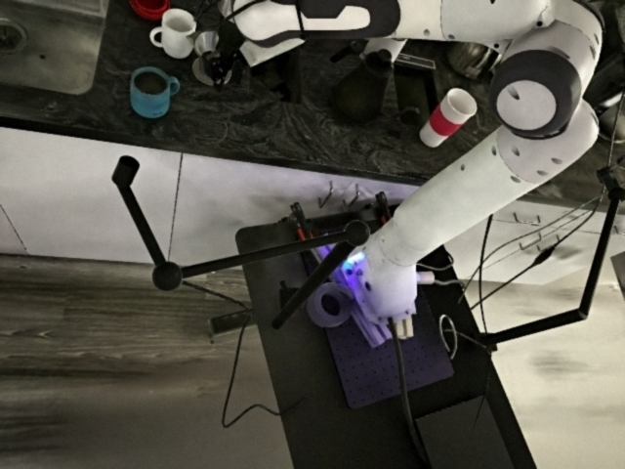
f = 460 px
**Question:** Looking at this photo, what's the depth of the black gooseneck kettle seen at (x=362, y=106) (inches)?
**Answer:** That's 48 inches.

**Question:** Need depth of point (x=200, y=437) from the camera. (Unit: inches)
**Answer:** It's roughly 64 inches from the lens.

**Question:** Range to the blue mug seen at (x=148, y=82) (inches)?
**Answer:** Around 42 inches.

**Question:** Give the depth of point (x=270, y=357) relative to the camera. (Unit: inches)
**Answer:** About 42 inches from the camera.

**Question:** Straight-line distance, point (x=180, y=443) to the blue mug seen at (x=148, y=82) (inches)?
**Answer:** 47 inches

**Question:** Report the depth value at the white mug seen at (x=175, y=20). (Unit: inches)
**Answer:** The camera is 45 inches from the white mug seen at (x=175, y=20).

